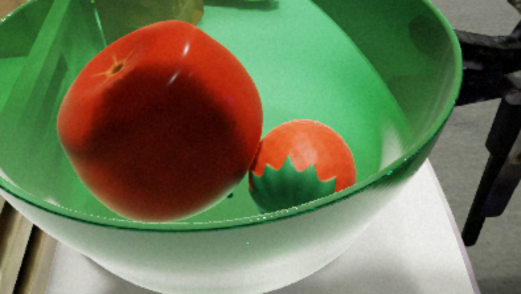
Prompt: How far should the jaws open to grab the red fruit at (x=158, y=155)? Roughly is fine. Write numbers in words.
Response: seven centimetres

Prompt: what depth is the red fruit at (x=158, y=155) at
Roughly is fine. Write numbers in words.
Response: fourteen centimetres

